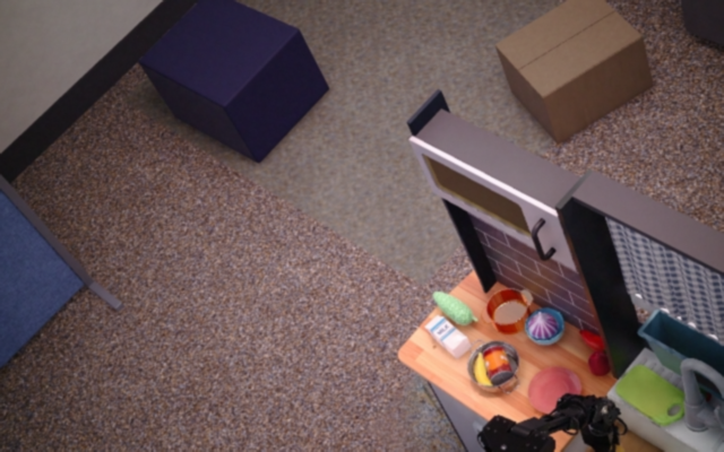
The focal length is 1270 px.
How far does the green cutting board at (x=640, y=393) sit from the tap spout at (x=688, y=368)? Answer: 0.22 meters
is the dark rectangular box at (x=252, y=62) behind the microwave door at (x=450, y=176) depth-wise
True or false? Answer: true
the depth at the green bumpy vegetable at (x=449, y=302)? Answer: 2.46 meters
